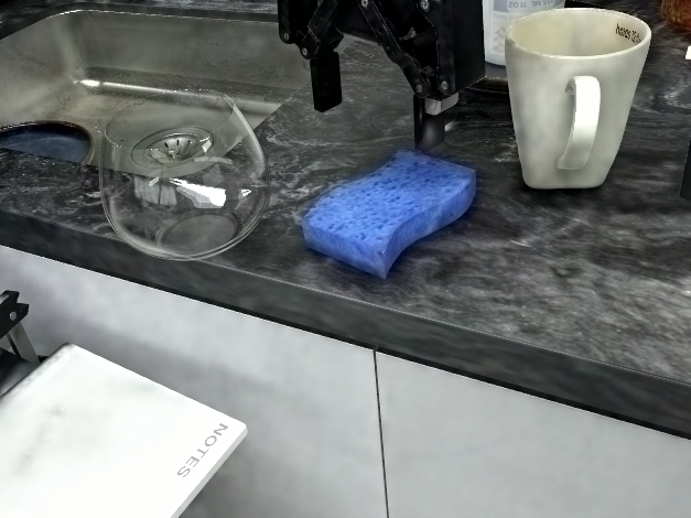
Relative to the camera, point (520, 23) sits at a depth of 50.6 cm.
The estimated depth of the blue sponge near (400, 209) from the camera is 47.9 cm.
The distance from the blue sponge near (400, 209) to the cream mug near (579, 98) is 13.2 cm.
The camera's distance to the clear container near (196, 195) comes out to 43.7 cm.
Of point (535, 125) and point (0, 77), the one in front from the camera's view is point (535, 125).
Depth-wise, of point (60, 379) and the cream mug near (579, 98), the nearer is the cream mug near (579, 98).
The estimated distance from the clear container near (196, 195) to point (60, 379) is 24.4 cm.
The depth of point (95, 229) is 53.7 cm.
